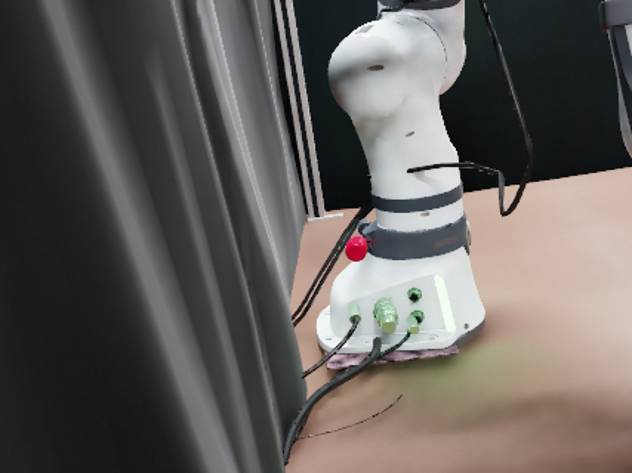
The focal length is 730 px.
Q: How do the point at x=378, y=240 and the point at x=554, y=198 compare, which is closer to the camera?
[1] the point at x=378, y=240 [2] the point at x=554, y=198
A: 1
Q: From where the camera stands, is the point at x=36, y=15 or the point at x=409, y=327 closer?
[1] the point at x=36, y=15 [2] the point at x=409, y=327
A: 1
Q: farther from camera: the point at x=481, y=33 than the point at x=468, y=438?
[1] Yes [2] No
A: 1
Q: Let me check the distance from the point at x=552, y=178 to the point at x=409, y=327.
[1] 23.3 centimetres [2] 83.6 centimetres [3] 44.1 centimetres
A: 2
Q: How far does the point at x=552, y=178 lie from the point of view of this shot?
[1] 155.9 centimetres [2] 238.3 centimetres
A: 1
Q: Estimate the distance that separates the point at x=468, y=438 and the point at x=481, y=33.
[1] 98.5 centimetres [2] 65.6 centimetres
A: 1
